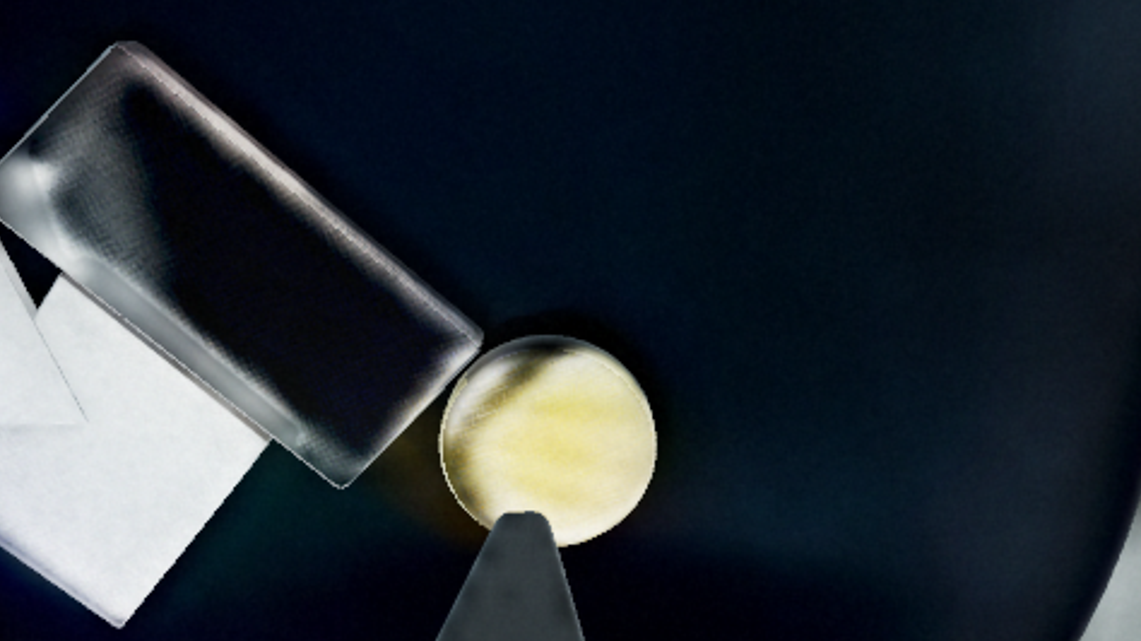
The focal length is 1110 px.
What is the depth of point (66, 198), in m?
0.380
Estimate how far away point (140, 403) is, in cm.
41.5
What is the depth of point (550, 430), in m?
0.409
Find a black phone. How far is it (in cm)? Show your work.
Position in the image: (162, 184)
Edge pixels: (48, 113), (412, 419)
Size in pixels = √((412 - 48)² + (419 - 113)²) = 476 px
Real size ≈ 15.9 cm
Depth = focal length · real size / size in pixels = 1110 · 15.9 / 476 = 37.1 cm
